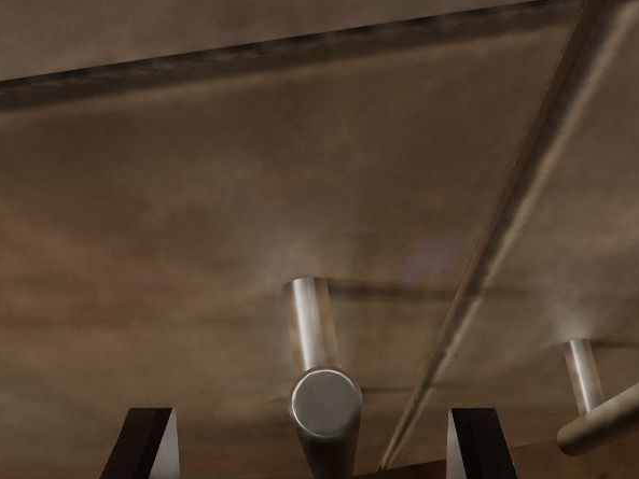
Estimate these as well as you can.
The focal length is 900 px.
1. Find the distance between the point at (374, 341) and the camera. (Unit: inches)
Approximately 10 inches
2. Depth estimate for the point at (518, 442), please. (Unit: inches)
Approximately 27 inches
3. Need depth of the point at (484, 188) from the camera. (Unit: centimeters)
Approximately 15 centimeters
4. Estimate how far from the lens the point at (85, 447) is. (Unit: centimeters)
Approximately 34 centimeters
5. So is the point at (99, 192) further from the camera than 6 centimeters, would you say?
Yes
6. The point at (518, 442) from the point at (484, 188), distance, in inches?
Approximately 22 inches
